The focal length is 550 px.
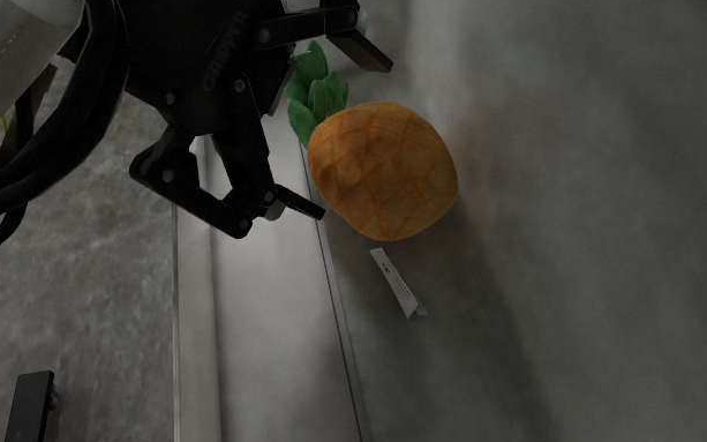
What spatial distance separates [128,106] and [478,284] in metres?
1.609

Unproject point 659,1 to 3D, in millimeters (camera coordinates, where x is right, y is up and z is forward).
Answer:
(87, 63, 158)

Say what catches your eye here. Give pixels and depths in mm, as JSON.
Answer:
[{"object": "pineapple plush toy", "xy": [395, 156], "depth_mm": 308}]

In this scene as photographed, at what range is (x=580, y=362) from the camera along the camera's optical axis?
24.4cm

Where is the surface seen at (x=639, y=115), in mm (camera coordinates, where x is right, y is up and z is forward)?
(90, 33, 176)

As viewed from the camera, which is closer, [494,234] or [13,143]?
[13,143]

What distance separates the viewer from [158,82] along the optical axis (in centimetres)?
20.9

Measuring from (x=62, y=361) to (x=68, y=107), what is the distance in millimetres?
1329

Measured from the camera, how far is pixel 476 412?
0.305 metres

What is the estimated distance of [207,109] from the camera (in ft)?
0.777

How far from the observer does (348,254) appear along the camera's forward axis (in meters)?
0.362

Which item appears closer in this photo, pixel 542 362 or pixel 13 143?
pixel 13 143

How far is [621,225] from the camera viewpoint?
7.73 inches

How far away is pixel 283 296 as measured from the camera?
349mm

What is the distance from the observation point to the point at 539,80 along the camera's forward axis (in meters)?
0.233

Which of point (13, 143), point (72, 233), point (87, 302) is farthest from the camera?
point (72, 233)

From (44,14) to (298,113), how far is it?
235 millimetres

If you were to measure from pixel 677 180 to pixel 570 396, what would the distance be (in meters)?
0.132
